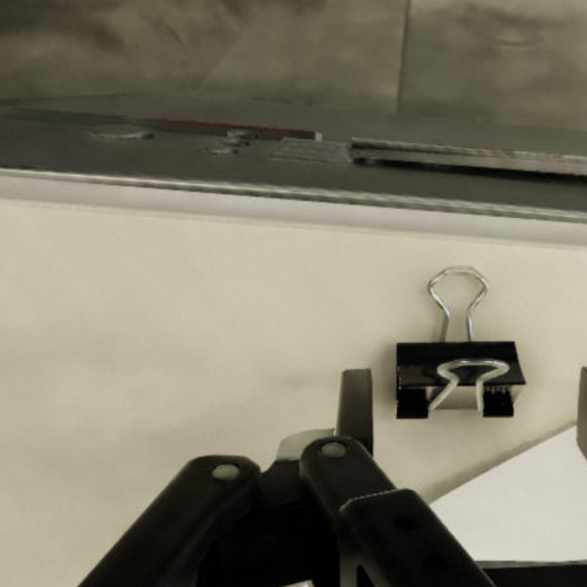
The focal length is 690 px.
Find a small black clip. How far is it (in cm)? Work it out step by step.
Position in the image: (426, 364)
Edge pixels: (460, 265), (460, 409)
Apparent span = 409 - 265 = 144 px
Actual span ≈ 4.0 cm
Distance from the camera = focal length × actual span / apparent span = 690 × 4.0 / 144 = 19.2 cm
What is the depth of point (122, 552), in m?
0.095
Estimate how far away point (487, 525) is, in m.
0.200
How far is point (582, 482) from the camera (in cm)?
20.0
